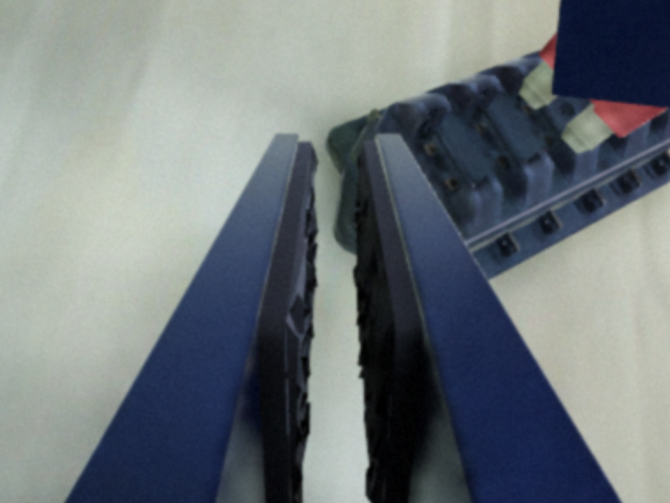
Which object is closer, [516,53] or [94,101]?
[94,101]

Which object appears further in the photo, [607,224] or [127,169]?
[607,224]

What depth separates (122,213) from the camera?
0.415 ft

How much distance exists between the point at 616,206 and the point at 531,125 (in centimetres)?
4.6

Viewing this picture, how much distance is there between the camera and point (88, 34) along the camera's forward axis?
0.457 feet

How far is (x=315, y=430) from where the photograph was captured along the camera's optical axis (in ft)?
0.399

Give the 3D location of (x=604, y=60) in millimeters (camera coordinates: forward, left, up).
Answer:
(68, -33, 23)

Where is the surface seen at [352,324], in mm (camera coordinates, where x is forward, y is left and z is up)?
(131, -4, -17)

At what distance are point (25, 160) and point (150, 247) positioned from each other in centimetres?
3.5

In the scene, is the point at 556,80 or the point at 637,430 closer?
the point at 556,80

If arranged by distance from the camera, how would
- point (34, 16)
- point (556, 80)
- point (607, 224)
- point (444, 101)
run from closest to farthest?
point (556, 80) → point (444, 101) → point (34, 16) → point (607, 224)

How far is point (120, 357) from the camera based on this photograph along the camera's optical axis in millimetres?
116

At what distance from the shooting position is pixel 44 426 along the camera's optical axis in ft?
0.357

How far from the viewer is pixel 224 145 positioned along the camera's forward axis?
0.138 m

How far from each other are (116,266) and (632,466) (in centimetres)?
13.2

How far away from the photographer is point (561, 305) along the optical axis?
14.7cm

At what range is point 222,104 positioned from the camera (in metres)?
0.142

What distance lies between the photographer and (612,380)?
144 mm

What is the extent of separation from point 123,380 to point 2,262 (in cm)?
3.6

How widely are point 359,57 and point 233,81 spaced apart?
0.038m

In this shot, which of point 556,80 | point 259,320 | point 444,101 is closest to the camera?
point 259,320

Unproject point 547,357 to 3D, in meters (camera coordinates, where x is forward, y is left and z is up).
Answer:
(0.141, -0.054, -0.027)
